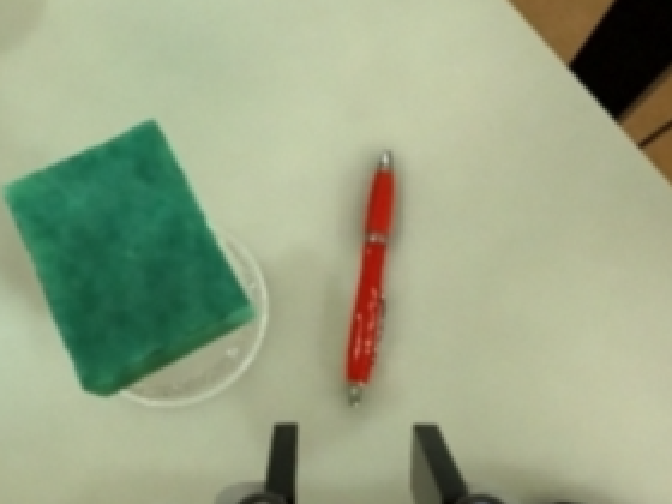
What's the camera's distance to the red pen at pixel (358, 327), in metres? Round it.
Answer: ~0.27m
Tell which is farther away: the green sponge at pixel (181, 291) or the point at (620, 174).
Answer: the point at (620, 174)
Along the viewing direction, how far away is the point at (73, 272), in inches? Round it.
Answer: ~7in
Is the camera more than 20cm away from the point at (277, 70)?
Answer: yes
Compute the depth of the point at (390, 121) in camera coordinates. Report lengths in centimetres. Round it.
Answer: ~32cm
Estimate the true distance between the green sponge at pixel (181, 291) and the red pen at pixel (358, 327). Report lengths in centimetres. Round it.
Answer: ~11cm
